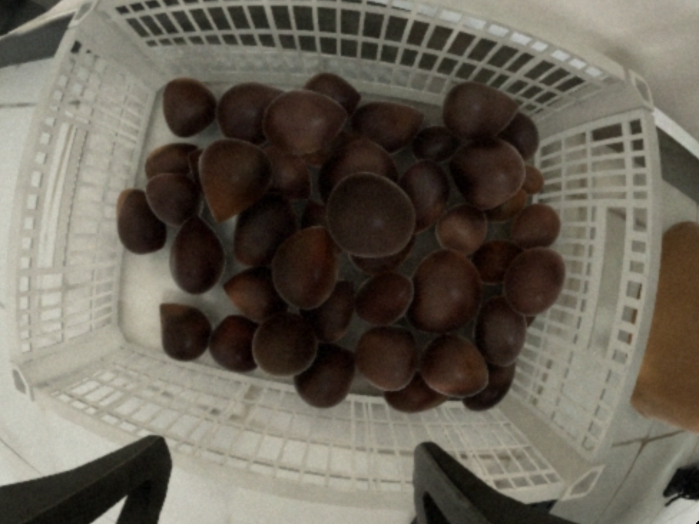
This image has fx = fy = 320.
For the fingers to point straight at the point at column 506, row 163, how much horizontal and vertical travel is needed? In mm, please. Move 140 mm right and 96 mm up.
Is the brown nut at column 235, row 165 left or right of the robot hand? Confirmed: left.
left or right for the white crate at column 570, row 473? The answer is right.
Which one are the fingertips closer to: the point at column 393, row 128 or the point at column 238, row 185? The point at column 238, row 185 sits closer.
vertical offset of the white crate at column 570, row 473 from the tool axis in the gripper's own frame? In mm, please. It's 104 mm down.
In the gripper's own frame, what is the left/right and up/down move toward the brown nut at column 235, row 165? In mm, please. Move 42 mm left and 90 mm up.
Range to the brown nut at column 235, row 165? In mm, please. Its depth is about 193 mm.
